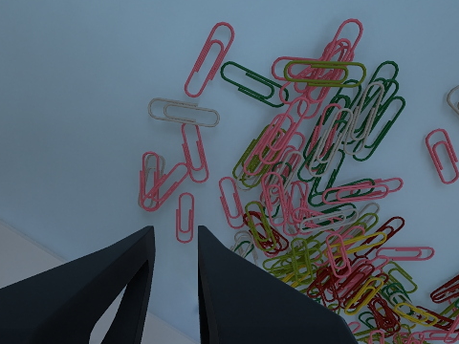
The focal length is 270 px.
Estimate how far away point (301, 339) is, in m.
0.04
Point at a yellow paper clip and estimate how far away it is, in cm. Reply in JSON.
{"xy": [350, 250], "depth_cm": 12.6}
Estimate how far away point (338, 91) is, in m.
0.10
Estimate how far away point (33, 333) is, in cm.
3.6
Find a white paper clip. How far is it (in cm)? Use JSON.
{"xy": [179, 105], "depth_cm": 10.5}
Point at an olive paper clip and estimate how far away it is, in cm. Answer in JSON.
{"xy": [336, 64], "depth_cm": 9.1}
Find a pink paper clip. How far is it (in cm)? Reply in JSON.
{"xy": [190, 222], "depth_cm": 12.8}
